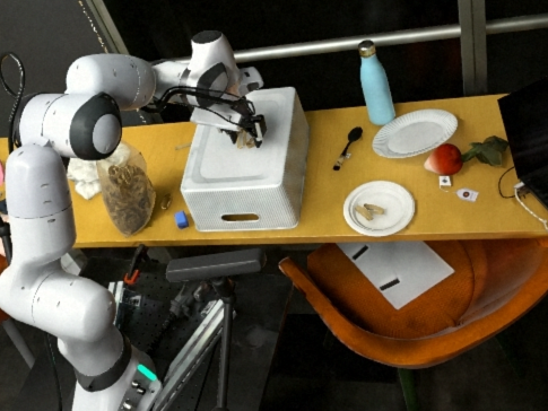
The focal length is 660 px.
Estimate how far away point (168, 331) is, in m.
1.561
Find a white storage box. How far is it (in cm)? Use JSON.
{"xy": [271, 172], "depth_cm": 161.9}
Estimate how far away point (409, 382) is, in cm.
177.6
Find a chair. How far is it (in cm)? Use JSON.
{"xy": [411, 335], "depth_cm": 169.4}
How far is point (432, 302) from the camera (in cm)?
172.9
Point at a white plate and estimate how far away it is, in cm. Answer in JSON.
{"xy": [372, 193], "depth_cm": 168.3}
